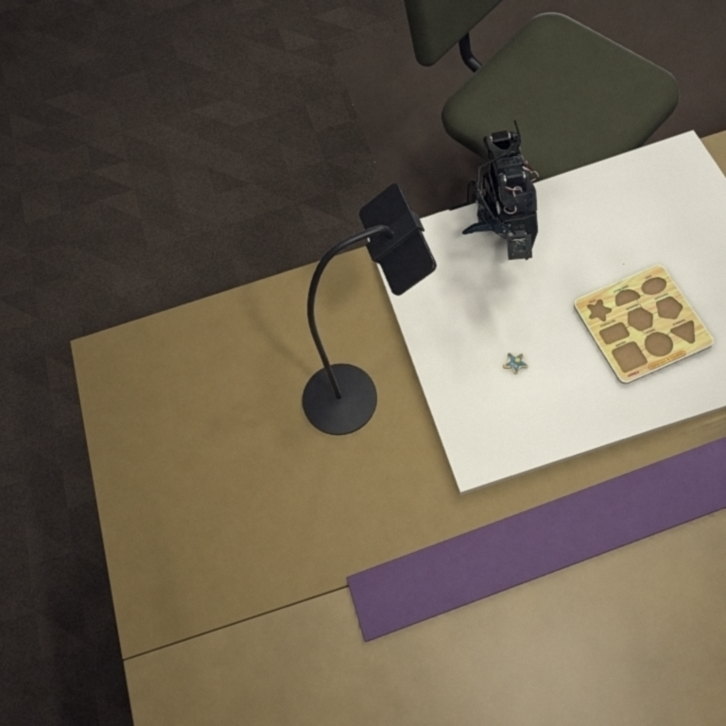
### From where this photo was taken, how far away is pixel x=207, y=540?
5 feet.

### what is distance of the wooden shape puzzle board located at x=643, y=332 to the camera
5 feet.

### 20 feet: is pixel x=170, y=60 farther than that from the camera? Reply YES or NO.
NO.

